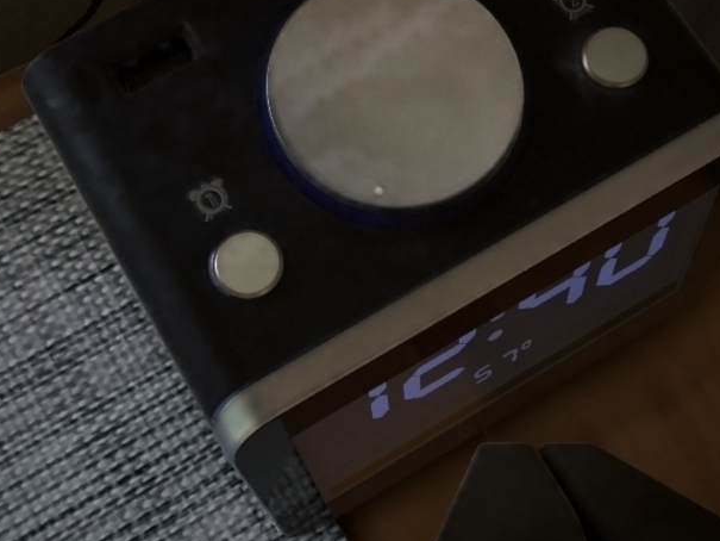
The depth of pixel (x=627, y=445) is 21 cm.
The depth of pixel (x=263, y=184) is 15 cm.
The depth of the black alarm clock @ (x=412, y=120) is 15 cm.
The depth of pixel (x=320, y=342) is 15 cm.
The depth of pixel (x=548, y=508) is 6 cm.
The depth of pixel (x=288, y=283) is 15 cm.
